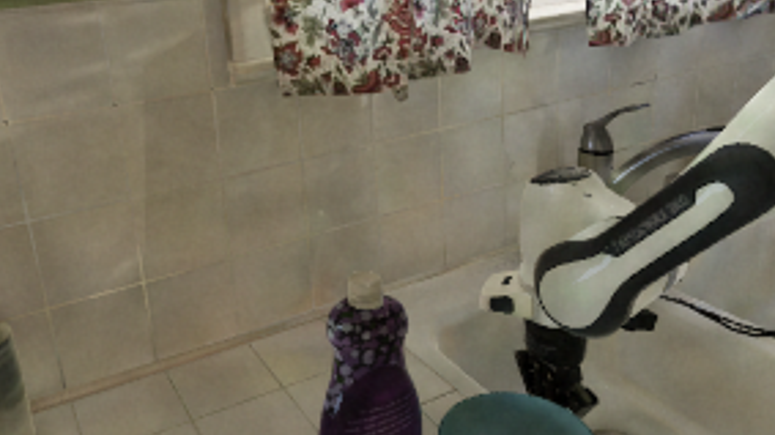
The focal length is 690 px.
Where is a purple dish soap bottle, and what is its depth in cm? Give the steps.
Position in the image: (349, 433)
Endpoints: (328, 384), (413, 384)
Span in pixels = 413 − 328 = 85 px
Actual span ≈ 7.4 cm
Distance from the camera = focal length × actual span / span in pixels = 690 × 7.4 / 85 = 60.1 cm
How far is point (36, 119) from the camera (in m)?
0.747
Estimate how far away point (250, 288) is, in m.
0.923
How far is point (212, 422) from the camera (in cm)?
77.8
